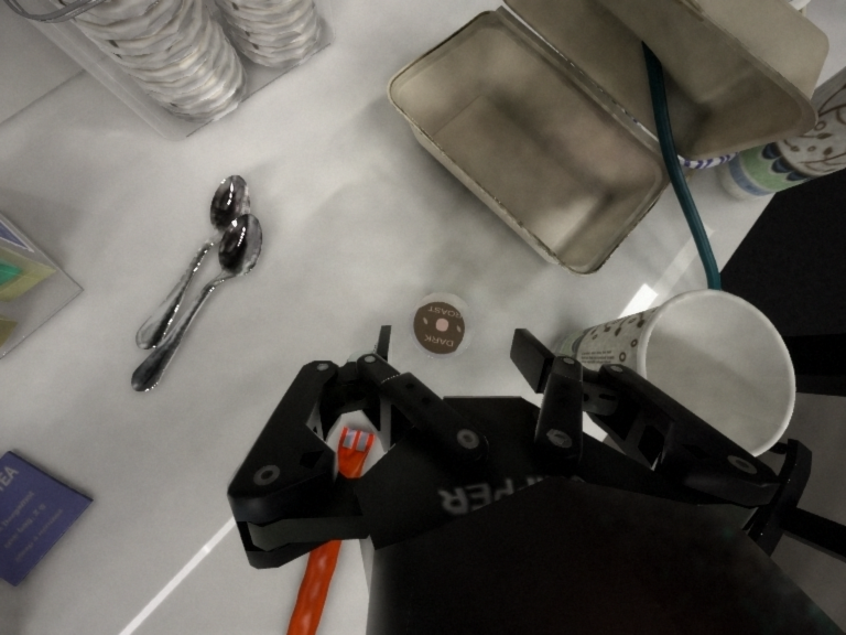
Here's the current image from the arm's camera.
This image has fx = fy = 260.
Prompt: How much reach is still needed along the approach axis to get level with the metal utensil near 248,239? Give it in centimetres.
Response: 9.8 centimetres

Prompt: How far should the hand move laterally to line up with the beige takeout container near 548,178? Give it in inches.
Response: Right 4.8 inches

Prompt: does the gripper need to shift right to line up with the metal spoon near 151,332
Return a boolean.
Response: False

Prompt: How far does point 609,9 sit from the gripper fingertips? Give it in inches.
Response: 10.6 inches

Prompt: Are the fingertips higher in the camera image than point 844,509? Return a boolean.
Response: True

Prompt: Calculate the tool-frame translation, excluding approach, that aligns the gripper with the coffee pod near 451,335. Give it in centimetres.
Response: Right 0.5 centimetres; down 1.2 centimetres

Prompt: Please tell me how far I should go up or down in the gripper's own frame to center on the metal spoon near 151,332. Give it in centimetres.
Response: Down 1.9 centimetres

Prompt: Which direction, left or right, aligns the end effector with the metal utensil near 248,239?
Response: Left

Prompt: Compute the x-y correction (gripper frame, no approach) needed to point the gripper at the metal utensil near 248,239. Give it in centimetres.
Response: Left 16.6 centimetres; up 5.1 centimetres

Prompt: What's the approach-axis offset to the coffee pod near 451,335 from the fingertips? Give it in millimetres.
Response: 24 millimetres

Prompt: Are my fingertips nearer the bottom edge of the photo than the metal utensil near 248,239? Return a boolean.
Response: True

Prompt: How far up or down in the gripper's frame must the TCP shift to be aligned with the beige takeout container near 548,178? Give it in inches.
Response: Up 4.2 inches

